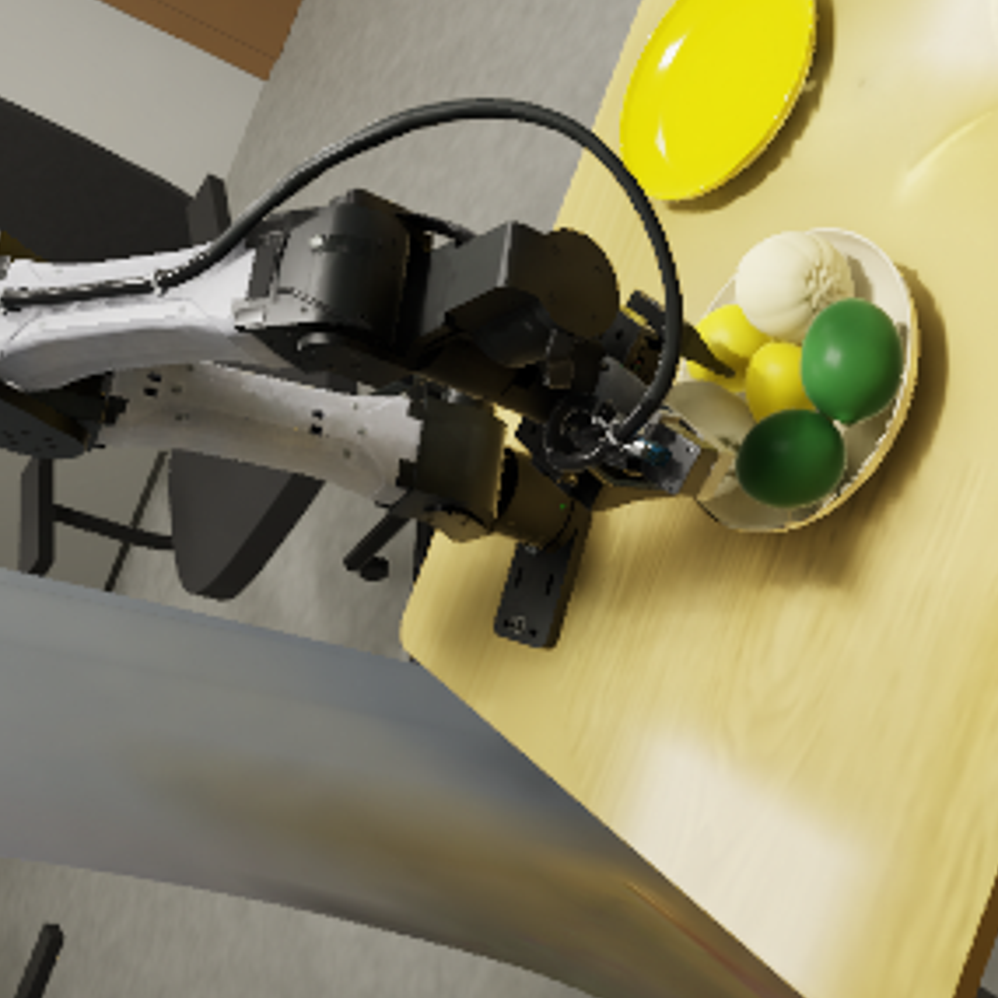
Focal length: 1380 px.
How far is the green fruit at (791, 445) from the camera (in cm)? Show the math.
Real size ≈ 5.5 cm
Opposite edges: (791, 410), (791, 507)
Size in pixels = 507 - 410 = 97 px
Distance from the camera = focal length × real size / size in pixels = 1380 × 5.5 / 97 = 78.2 cm
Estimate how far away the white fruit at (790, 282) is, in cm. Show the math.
Real size ≈ 6.6 cm
Opposite edges: (749, 318), (833, 245)
Size in pixels = √((833 - 749)² + (318 - 245)²) = 111 px
Distance from the camera = focal length × real size / size in pixels = 1380 × 6.6 / 111 = 82.1 cm
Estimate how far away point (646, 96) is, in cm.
109.8
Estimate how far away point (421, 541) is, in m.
2.37
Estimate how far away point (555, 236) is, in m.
0.68
